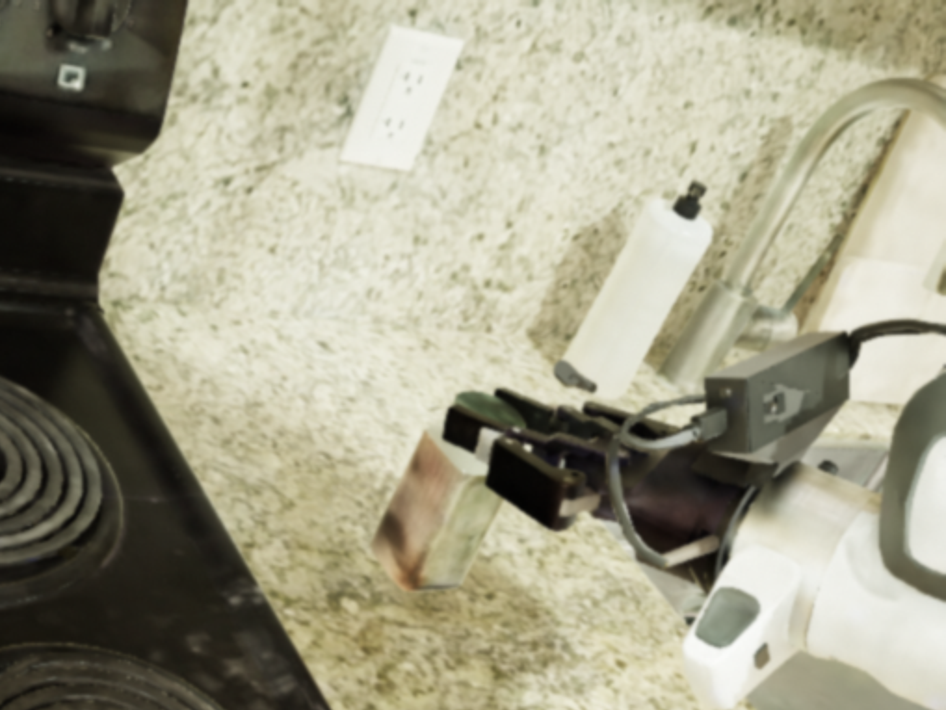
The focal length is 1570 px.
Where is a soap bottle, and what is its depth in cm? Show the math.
Position in the image: (593, 352)
Edge pixels: (604, 283), (665, 317)
Span in pixels = √((665 - 604)² + (317 - 283)²) = 70 px
True span ≈ 6.1 cm
Distance = focal length × true span / span in pixels = 1570 × 6.1 / 70 = 136.8 cm
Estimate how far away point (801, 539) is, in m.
0.755
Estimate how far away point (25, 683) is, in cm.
75.1
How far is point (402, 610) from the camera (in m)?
1.038
